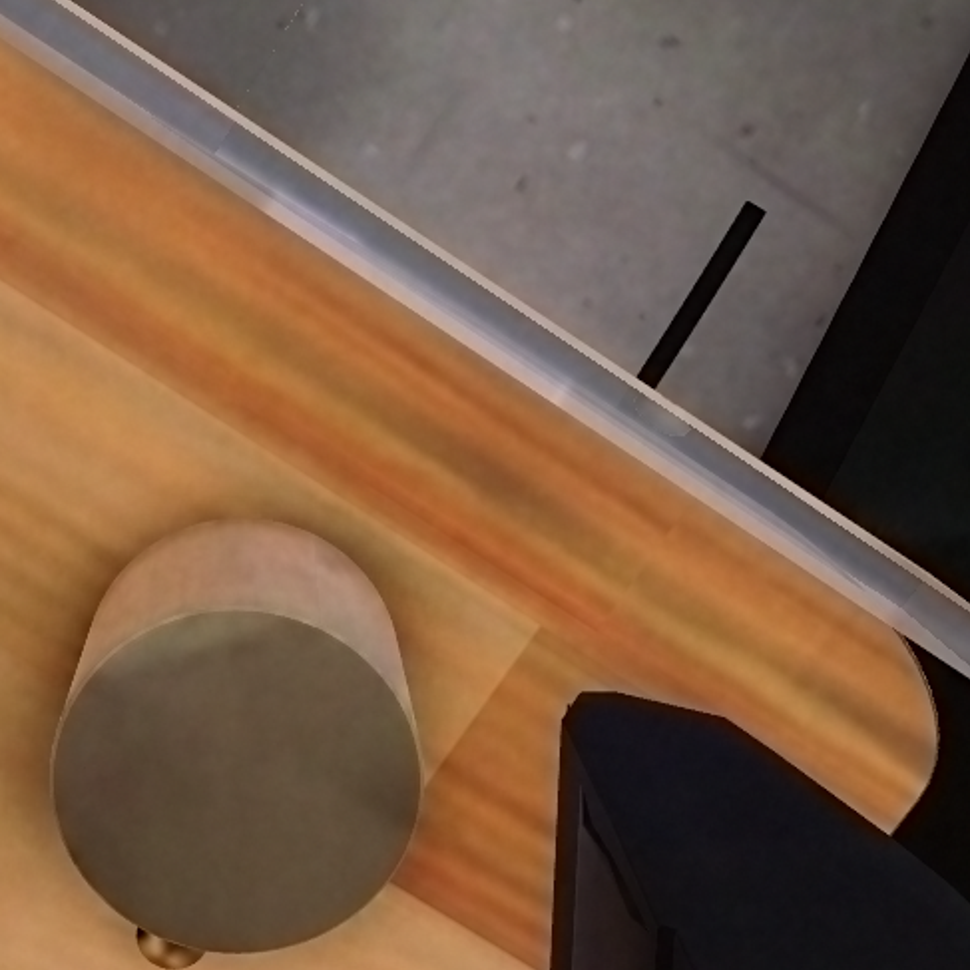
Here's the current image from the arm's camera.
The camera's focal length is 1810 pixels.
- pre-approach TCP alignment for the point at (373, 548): right by 1.1 centimetres; up by 1.0 centimetres
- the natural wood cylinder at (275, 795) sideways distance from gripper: right by 0.2 centimetres
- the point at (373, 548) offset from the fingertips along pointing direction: 4.3 centimetres
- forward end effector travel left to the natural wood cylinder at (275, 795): 1.4 centimetres
